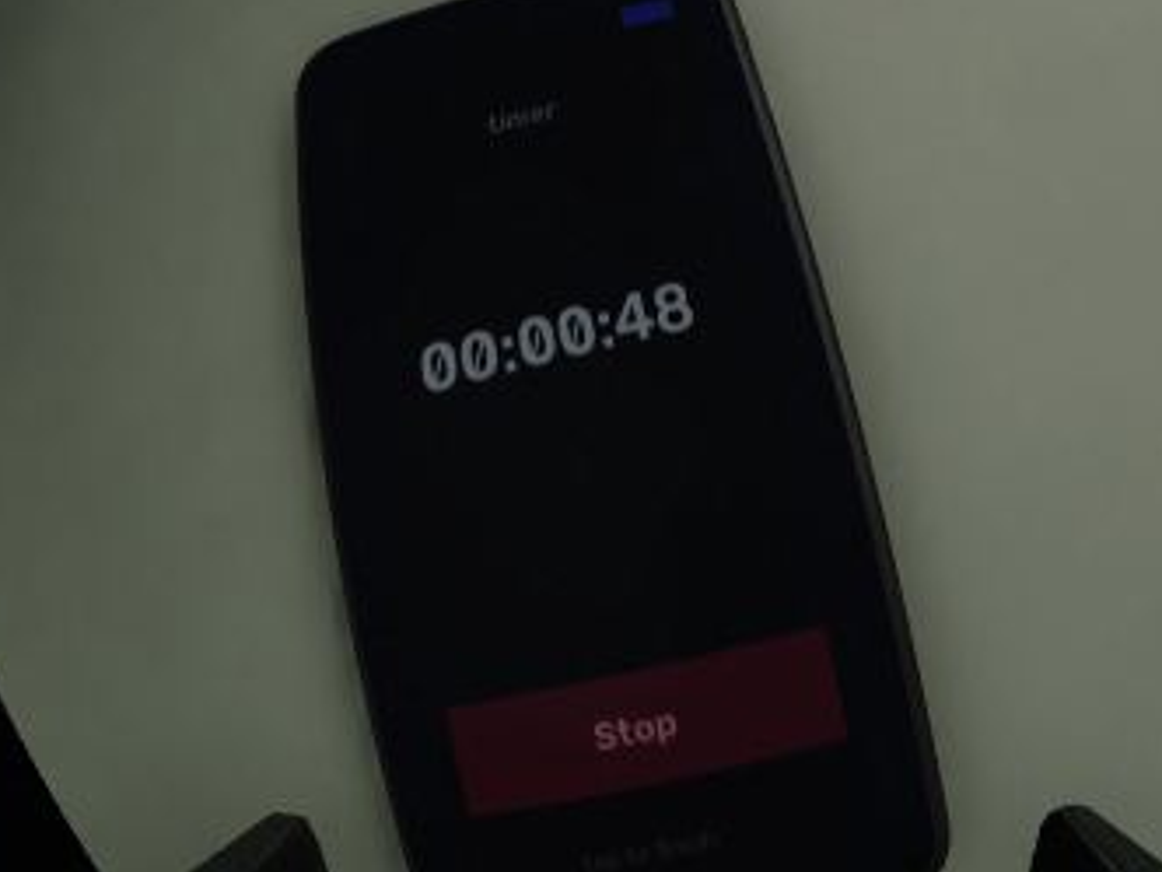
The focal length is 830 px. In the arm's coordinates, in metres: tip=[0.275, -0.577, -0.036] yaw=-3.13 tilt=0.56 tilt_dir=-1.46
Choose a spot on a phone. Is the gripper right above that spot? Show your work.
Phone: at (537, 201)
Spot straight below the gripper: (686, 811)
Offset right in the picture ≈ -0.025 m
Offset up in the picture ≈ 0.094 m
Picture right, in the arm's axes = (cos(yaw), sin(yaw)) = (cos(-3.13), sin(-3.13)) = (-1.000, -0.012)
Picture up, in the arm's axes = (-sin(yaw), cos(yaw)) = (0.012, -1.000)
Move = offset right × picture right + offset up × picture up = -0.025 × (-1.000, -0.012) + 0.094 × (0.012, -1.000) = (0.026, -0.094) m
New position = tip + move = (0.275, -0.577) + (0.026, -0.094) = (0.301, -0.671) m
Length of the move = √(0.026² + (-0.094)²) = 0.098 m
Lined up (within 0.02 m)? 0.098 ≥ 0.02, so no
